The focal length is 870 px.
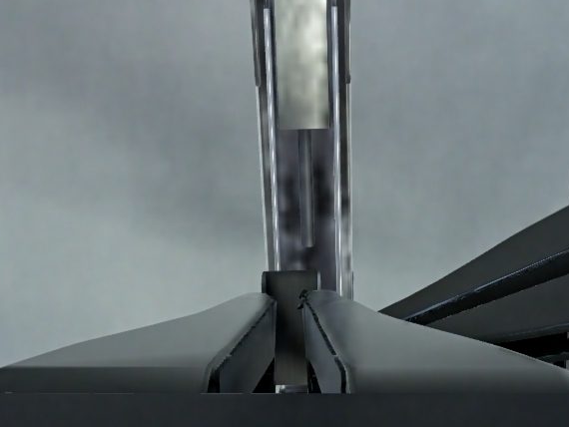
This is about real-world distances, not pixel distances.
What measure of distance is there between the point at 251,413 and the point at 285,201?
94 millimetres

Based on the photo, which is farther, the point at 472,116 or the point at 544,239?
the point at 472,116

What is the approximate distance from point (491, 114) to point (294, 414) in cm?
23.0

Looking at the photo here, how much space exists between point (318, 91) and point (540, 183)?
17.6 centimetres

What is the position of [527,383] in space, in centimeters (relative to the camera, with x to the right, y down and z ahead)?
(1.9, 1.3, 6.8)

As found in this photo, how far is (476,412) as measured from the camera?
0.061 meters

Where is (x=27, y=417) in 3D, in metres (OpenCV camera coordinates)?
(-0.018, 0.014, 0.061)

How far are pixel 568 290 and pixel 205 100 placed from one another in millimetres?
107

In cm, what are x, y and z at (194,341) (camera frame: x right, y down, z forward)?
(-0.9, 1.2, 8.5)

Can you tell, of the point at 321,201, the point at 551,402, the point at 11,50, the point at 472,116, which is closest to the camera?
the point at 551,402

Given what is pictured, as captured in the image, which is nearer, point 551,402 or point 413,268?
point 551,402

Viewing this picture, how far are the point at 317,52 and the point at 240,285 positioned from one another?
11.9 centimetres

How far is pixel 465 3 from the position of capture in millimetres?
259

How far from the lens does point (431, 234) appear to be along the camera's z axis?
279 millimetres

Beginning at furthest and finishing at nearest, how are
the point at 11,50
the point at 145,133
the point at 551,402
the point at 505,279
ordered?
the point at 145,133 > the point at 11,50 > the point at 505,279 > the point at 551,402

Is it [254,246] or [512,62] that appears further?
[512,62]

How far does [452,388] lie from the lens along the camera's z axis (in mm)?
67

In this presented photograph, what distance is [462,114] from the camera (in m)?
0.271

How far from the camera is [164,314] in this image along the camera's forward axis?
0.782 feet

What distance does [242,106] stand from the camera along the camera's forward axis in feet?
0.759

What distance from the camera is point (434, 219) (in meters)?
0.278

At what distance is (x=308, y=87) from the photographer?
14.2cm

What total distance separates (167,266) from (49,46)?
6.7cm
